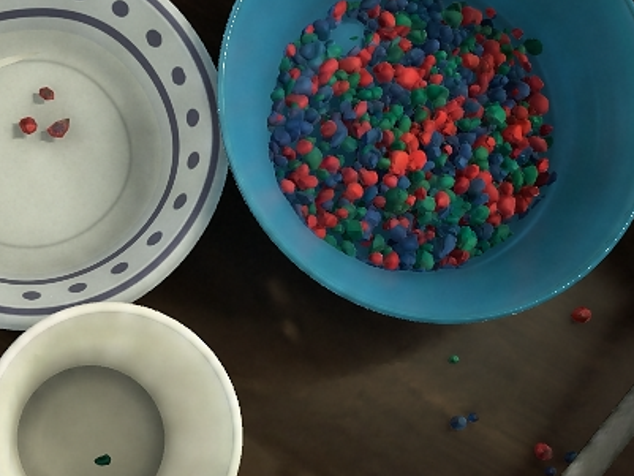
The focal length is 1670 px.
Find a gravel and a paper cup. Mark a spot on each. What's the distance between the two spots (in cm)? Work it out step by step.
Gravel: at (416, 132), depth ≈ 69.1 cm
Paper cup: at (125, 356), depth ≈ 64.0 cm
Difference in the image plane ≈ 14.8 cm
Depth difference = 69.1 − 64.0 = 5.1 cm
Distance = √(difference in the image plane² + depth difference²) = √(14.8² + 5.1²) = 15.7 cm
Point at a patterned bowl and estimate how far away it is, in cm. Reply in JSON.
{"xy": [98, 225], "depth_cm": 68.4}
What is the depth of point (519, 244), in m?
0.68
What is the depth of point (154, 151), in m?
0.69
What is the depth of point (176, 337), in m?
0.57
